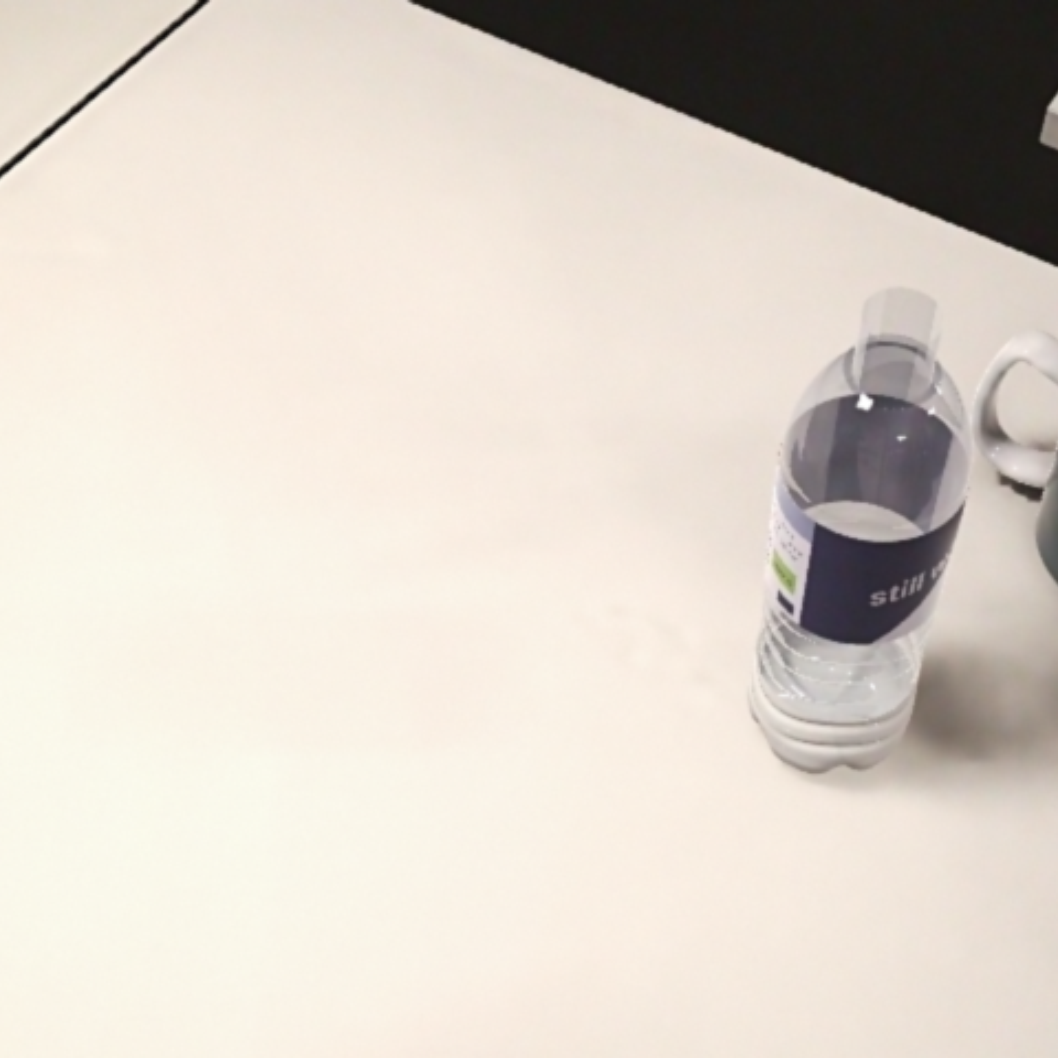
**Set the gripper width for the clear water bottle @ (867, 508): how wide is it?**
approximately 6 centimeters

